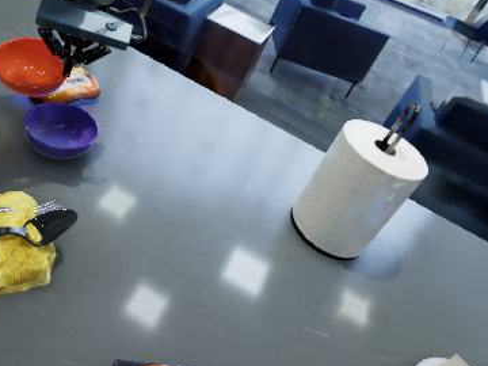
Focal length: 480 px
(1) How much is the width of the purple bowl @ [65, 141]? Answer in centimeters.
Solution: 14.1 cm
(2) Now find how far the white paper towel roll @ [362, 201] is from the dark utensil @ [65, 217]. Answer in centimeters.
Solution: 49.1 cm
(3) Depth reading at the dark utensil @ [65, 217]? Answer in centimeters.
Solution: 68.1 cm
